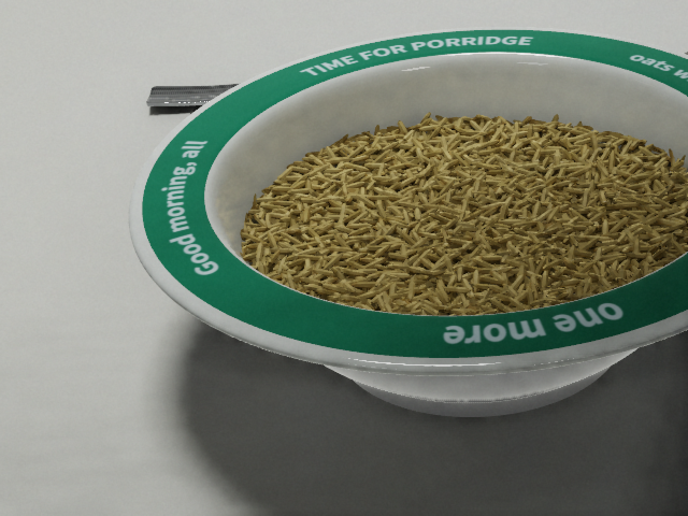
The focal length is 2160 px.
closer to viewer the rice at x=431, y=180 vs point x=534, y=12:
The rice at x=431, y=180
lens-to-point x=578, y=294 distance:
0.491 metres
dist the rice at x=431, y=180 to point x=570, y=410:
0.074 metres
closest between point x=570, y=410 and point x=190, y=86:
Point x=570, y=410
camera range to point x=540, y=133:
0.580 metres
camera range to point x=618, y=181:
0.545 metres
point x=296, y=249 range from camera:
0.529 metres
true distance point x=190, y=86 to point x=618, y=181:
0.182 metres
